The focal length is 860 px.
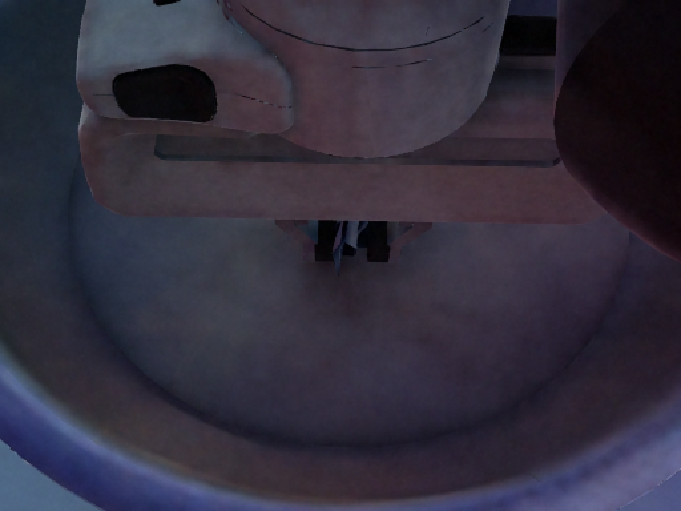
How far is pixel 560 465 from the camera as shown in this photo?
306mm

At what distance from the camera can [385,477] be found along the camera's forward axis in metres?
0.324

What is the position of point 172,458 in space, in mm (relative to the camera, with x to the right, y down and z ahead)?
(-61, 73, 312)

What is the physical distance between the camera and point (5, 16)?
423 millimetres

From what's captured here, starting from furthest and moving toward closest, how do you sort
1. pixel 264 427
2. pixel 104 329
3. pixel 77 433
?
pixel 104 329
pixel 264 427
pixel 77 433

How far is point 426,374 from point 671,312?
10.7 centimetres

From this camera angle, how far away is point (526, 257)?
412 mm

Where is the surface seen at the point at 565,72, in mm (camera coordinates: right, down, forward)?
(39, -32, 150)

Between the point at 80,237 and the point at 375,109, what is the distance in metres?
0.218

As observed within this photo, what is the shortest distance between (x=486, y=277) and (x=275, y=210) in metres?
0.121

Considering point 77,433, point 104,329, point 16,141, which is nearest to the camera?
point 77,433

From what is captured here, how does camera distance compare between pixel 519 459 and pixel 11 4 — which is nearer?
pixel 519 459

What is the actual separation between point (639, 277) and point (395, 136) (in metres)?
0.192

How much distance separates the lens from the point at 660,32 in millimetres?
129

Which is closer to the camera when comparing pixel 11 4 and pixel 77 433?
pixel 77 433

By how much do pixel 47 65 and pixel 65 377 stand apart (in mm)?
180

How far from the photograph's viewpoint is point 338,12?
8.54 inches

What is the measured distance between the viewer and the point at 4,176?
0.398 meters

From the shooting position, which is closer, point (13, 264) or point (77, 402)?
point (77, 402)

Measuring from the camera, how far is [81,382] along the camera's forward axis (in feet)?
1.110

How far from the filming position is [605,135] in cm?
14.8

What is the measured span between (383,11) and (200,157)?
0.373 feet

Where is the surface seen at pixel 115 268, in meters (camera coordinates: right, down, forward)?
(-0.105, 0.006, 0.404)
